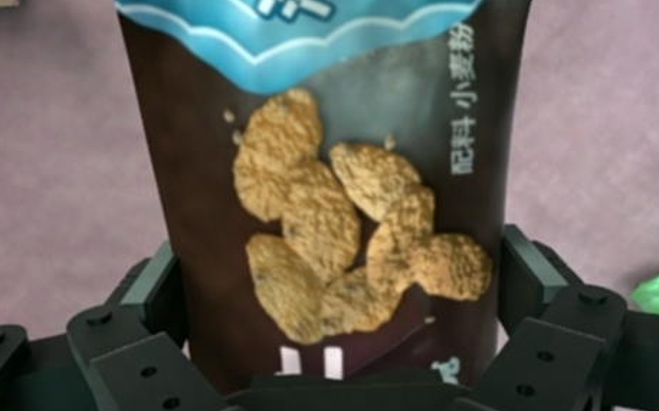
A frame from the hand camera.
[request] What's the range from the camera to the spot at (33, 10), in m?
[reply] Around 0.400 m.
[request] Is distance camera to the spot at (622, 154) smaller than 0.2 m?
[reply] No.
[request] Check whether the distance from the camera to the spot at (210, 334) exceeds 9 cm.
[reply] Yes.
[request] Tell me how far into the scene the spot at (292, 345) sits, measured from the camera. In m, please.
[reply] Around 0.131 m.
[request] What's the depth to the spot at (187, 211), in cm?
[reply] Around 12.8 cm.
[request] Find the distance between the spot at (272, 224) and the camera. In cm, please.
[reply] Around 12.0 cm.
